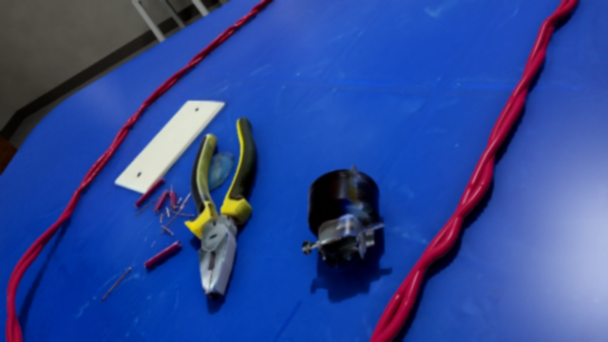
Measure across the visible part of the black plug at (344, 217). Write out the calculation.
True span ~ 4.9 cm
Edge pixels: (339, 271), (350, 170)
Span in pixels = sqrt((350 - 339)**2 + (271 - 170)**2) = 102 px
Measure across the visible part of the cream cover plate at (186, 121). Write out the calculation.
True span ~ 11.3 cm
Edge pixels: (129, 189), (210, 100)
Span in pixels = sqrt((210 - 129)**2 + (189 - 100)**2) = 120 px
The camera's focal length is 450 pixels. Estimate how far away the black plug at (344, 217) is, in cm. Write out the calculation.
Depth = focal length * true span / span in pixels = 450 * 4.9 / 102 = 21.6 cm
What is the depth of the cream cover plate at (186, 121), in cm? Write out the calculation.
Depth = focal length * true span / span in pixels = 450 * 11.3 / 120 = 42.4 cm
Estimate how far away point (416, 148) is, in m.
0.259
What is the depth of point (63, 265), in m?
0.369
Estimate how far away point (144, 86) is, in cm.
57.8
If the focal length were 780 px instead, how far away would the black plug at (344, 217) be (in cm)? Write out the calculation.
Depth = focal length * true span / span in pixels = 780 * 4.9 / 102 = 37.5 cm
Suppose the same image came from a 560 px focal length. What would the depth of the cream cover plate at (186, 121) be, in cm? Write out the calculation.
Depth = focal length * true span / span in pixels = 560 * 11.3 / 120 = 52.7 cm
